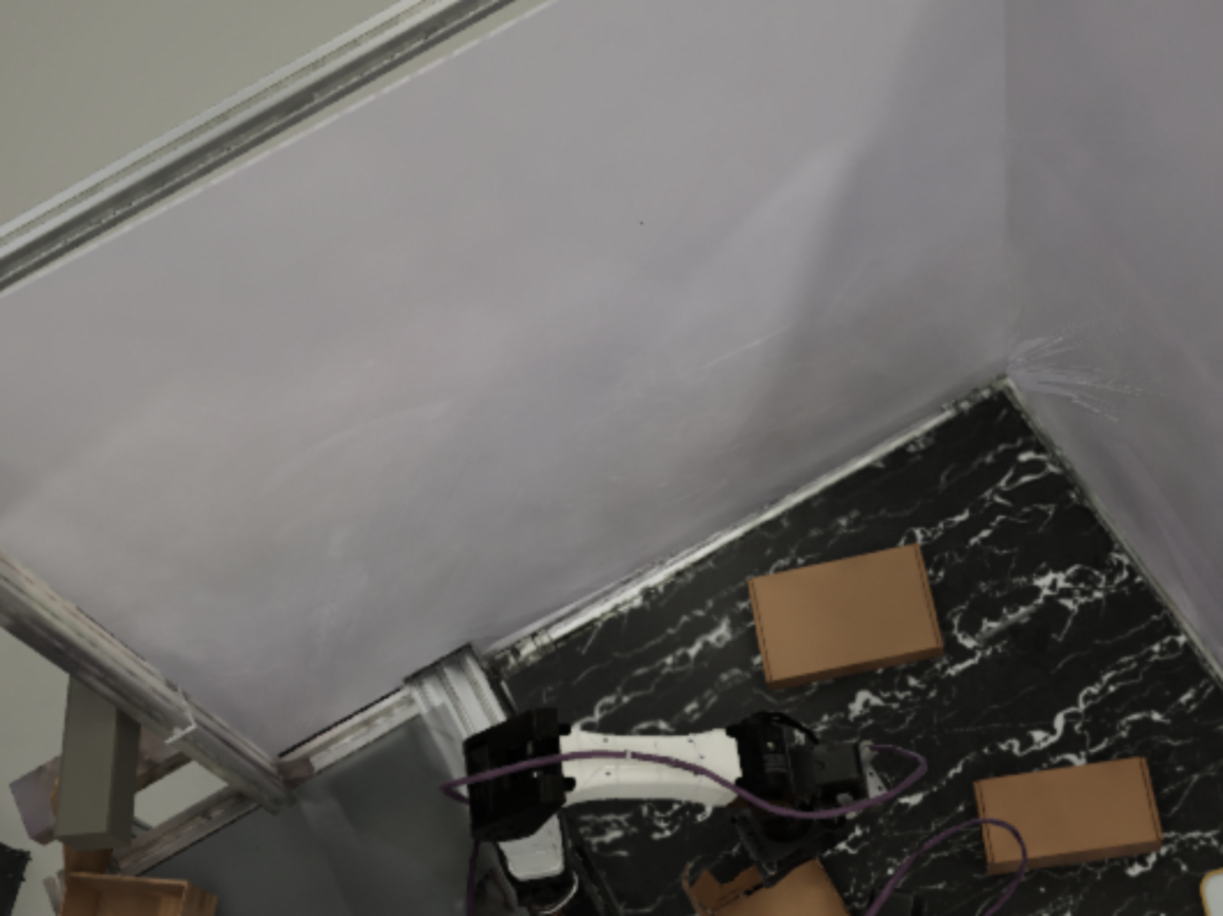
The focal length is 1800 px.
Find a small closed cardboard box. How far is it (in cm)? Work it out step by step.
Location: (1066, 833)
Edges: (1061, 768), (1074, 862)
Size in pixels = sqrt((1074 - 1061)^2 + (862 - 768)^2) = 95 px
Actual size: about 10.0 cm
Distance = focal length * actual size / size in pixels = 1800 * 10.0 / 95 = 189.5 cm
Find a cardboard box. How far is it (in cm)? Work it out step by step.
Location: (886, 597)
Edges: (756, 635), (932, 599)
Size in pixels = sqrt((932 - 756)^2 + (635 - 599)^2) = 180 px
Actual size: about 20.7 cm
Distance = focal length * actual size / size in pixels = 1800 * 20.7 / 180 = 207.0 cm
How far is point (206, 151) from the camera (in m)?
1.350
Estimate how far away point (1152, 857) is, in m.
1.941
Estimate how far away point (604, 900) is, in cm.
204.9
